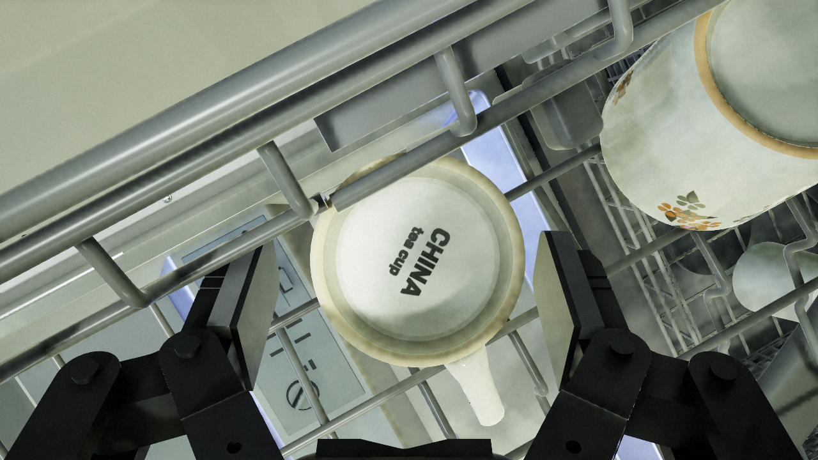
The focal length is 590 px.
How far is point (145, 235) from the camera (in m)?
0.525
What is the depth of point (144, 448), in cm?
12.6
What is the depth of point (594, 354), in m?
0.119
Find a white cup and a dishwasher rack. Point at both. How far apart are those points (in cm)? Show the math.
White cup: at (392, 263), depth ~ 14.6 cm
Dishwasher rack: at (676, 297), depth ~ 50.7 cm
Gap across the image ~ 23.9 cm
Depth gap = 50.7 - 14.6 = 36.1 cm
Total distance = sqrt(gap across the image**2 + depth gap**2) = sqrt(23.9**2 + 36.1**2) = 43.3 cm
